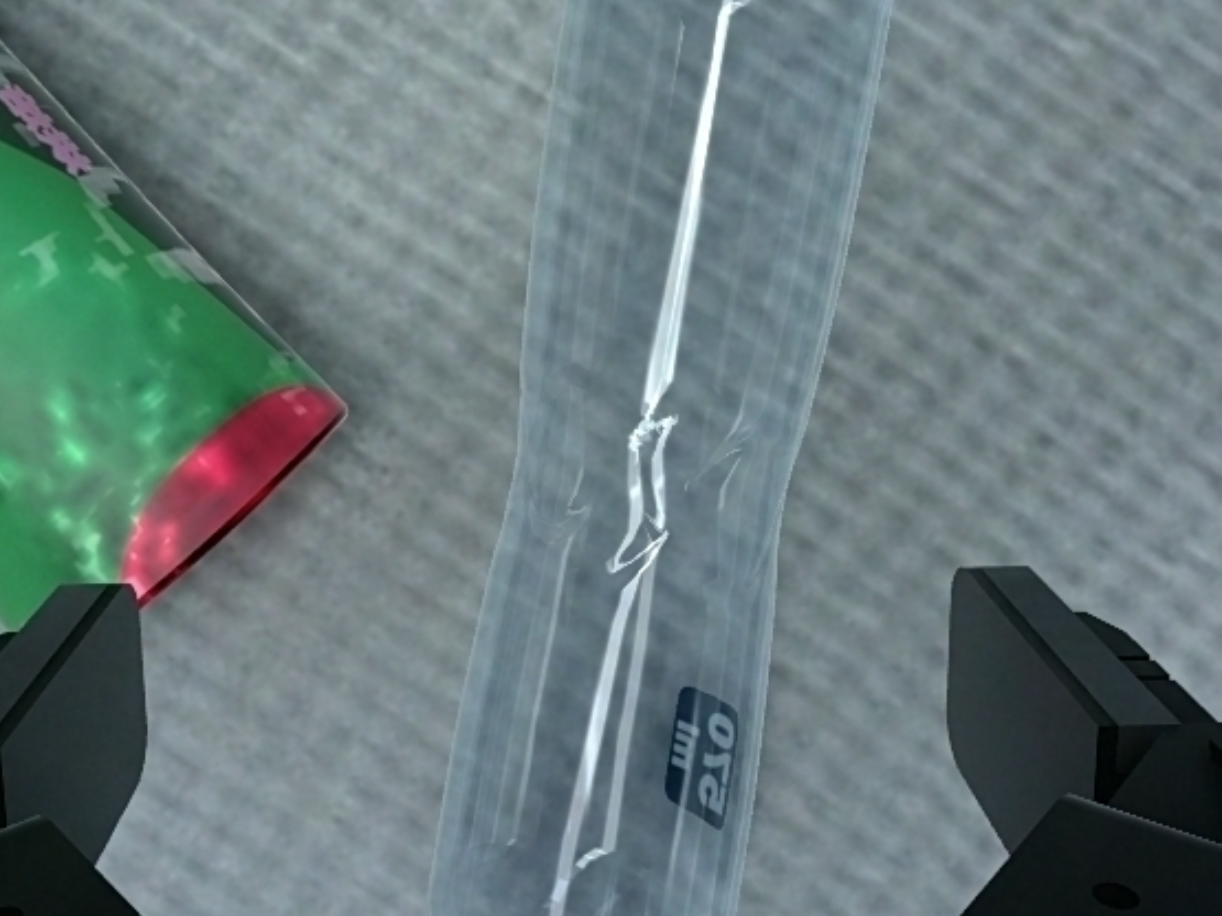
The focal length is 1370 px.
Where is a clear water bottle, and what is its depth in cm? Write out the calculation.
Position in the image: (738, 27)
Edges: (519, 401), (798, 444)
Size in the image = sqrt((798 - 519)**2 + (444 - 401)**2) = 282 px
Physical size ~ 5.0 cm
Depth = focal length * physical size / size in the image = 1370 * 5.0 / 282 = 24.3 cm
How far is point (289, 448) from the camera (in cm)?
22.4
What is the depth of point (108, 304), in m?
0.218
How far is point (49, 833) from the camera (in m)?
0.084
